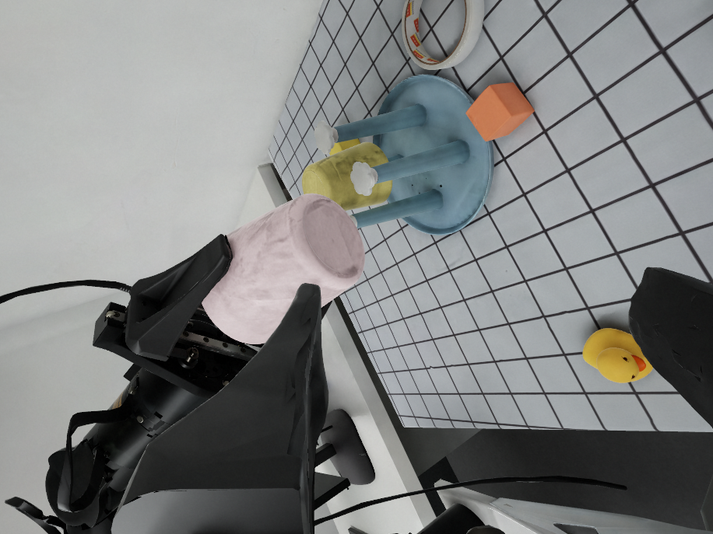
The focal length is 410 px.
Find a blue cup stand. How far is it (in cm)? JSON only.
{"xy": [419, 164], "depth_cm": 39.6}
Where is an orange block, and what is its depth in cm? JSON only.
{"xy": [486, 114], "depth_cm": 35.9}
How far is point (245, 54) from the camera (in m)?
0.592
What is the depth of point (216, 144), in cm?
76.8
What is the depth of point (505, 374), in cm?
47.7
